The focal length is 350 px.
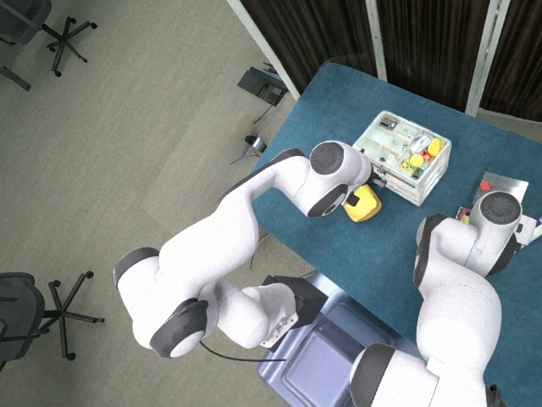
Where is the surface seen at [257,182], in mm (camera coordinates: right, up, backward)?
(-30, 44, -742)

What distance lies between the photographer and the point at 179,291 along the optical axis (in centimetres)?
59.6

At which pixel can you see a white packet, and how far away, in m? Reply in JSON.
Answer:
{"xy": [425, 141], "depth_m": 0.956}

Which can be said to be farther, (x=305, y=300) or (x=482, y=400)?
(x=305, y=300)

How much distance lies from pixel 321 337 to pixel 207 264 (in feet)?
2.30

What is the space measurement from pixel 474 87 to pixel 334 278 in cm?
97.0

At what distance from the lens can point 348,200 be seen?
2.763 ft

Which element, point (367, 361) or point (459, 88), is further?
point (459, 88)

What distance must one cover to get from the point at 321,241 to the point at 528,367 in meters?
0.67

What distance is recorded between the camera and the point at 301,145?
1.36 metres

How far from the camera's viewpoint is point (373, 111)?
4.157ft

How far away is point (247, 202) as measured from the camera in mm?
689

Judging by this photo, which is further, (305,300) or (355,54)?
(355,54)

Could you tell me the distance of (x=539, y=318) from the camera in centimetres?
94.5

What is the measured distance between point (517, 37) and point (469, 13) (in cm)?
16.3

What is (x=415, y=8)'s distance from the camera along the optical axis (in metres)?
1.29

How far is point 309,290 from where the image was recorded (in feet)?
4.60

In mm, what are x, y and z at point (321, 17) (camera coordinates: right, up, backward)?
(185, 682, -1281)
